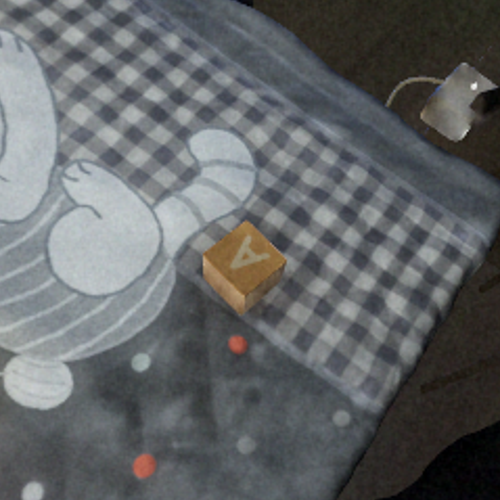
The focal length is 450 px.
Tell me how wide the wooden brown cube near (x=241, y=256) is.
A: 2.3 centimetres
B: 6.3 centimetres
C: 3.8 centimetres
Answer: C: 3.8 centimetres
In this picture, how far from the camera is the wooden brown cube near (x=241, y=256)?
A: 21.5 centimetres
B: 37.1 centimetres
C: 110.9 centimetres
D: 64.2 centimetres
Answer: A: 21.5 centimetres
